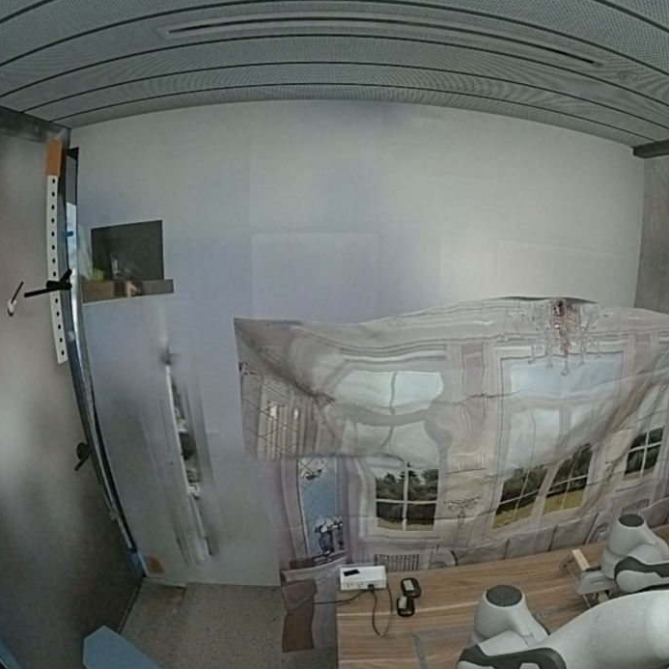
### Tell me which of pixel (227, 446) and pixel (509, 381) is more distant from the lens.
pixel (227, 446)

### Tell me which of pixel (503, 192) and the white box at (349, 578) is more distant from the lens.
pixel (503, 192)

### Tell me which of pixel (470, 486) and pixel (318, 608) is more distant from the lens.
pixel (318, 608)

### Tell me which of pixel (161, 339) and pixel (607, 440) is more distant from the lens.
pixel (161, 339)

